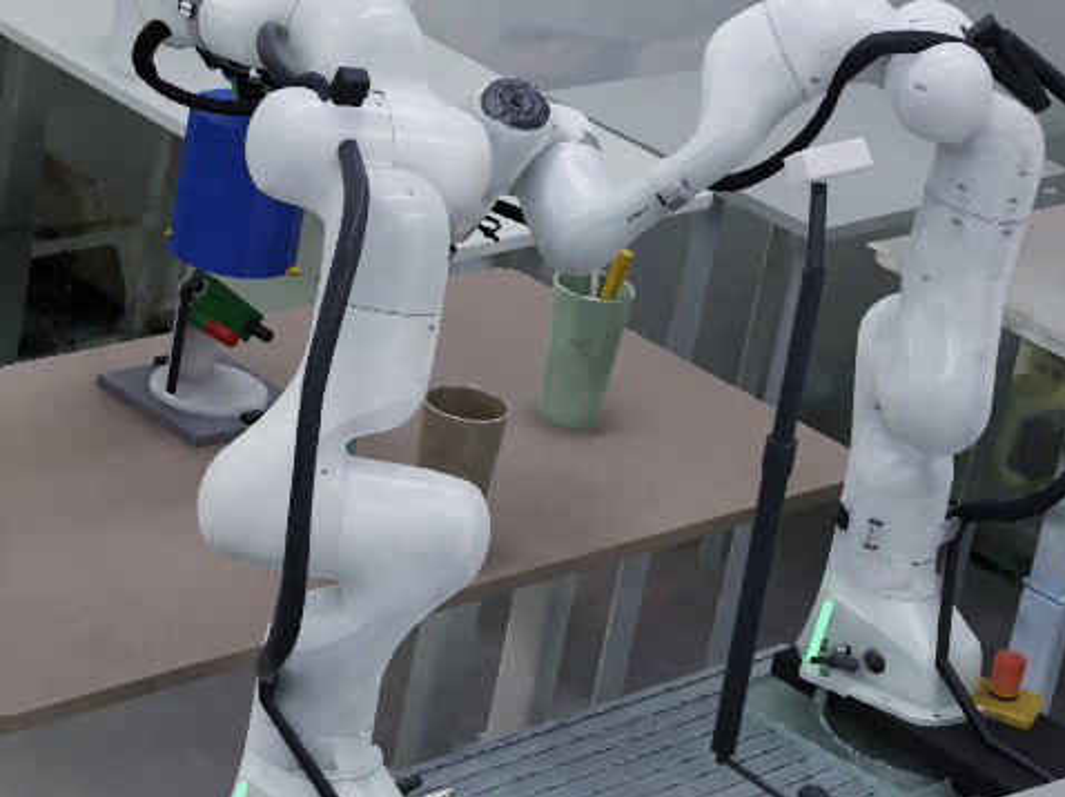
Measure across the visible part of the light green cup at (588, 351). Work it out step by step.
Real span ~ 7.8 cm
Opposite edges: (546, 345), (616, 355)
Span in the image = sqrt((616 - 546)**2 + (355 - 345)**2) = 71 px
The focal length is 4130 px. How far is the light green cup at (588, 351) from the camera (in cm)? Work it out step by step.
Depth = focal length * real span / span in the image = 4130 * 7.8 / 71 = 453.7 cm
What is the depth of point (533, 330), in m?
4.77
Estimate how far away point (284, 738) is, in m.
3.67
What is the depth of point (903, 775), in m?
4.25
